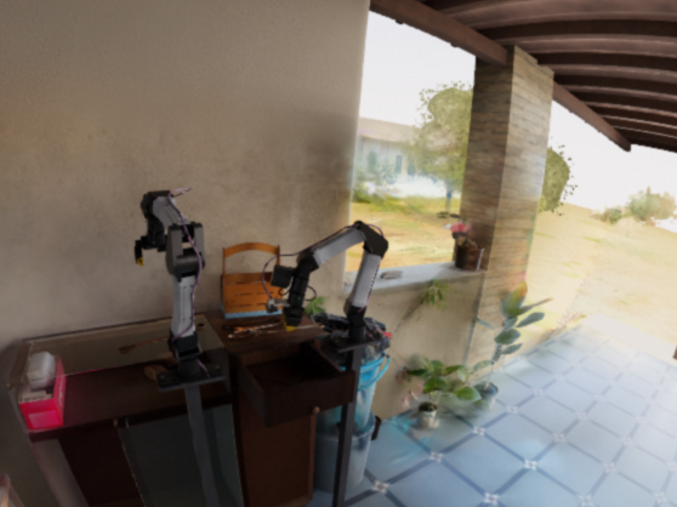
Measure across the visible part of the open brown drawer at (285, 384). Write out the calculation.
Actual span ≈ 38.0 cm
Opposite edges: (245, 393), (354, 370)
Span in the image = sqrt((354 - 245)^2 + (393 - 370)^2) = 111 px
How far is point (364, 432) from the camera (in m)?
1.795
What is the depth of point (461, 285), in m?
2.556
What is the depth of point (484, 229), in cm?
267.3
